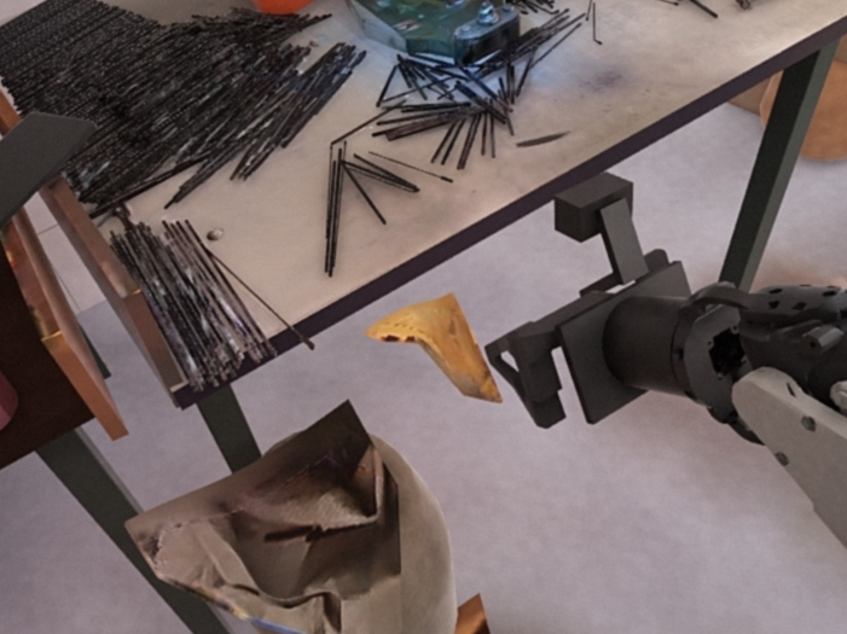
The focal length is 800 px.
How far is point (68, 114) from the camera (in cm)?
97.3
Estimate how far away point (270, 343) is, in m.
0.695
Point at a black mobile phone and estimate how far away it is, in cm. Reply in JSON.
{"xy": [30, 157], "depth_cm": 72.0}
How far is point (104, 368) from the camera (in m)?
1.629
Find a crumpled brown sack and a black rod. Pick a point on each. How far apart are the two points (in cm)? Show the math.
Crumpled brown sack: at (351, 620), depth ≈ 68.0 cm
Black rod: at (330, 255), depth ≈ 75.1 cm
Offset in the image plane ≈ 31.0 cm
Depth offset = 75.1 − 68.0 = 7.1 cm
Distance = √(offset in the image plane² + depth offset²) = √(31.0² + 7.1²) = 31.8 cm
